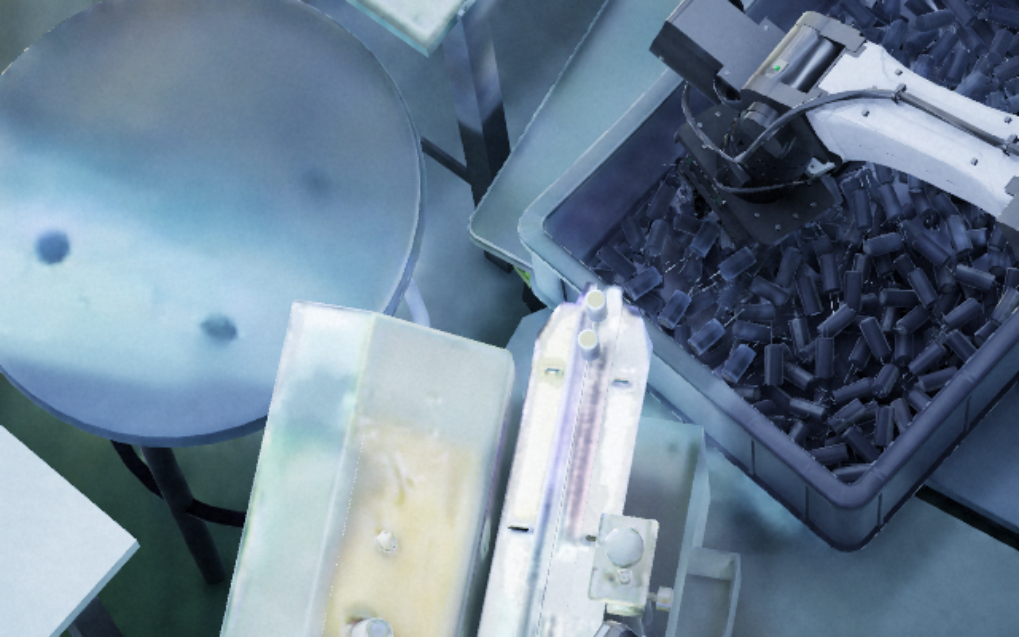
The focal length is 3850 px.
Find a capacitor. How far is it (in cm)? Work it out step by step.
Position in the image: (937, 252)
Endpoints: (915, 237), (947, 263)
Size in pixels = √((947 − 915)² + (263 − 237)²) = 41 px
Actual size ≈ 2.9 cm
Depth = focal length × actual size / size in pixels = 3850 × 2.9 / 41 = 272.3 cm
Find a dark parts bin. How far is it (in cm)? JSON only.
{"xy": [964, 410], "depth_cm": 260.0}
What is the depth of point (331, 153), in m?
2.691
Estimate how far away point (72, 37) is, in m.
2.736
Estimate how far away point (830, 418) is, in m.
2.663
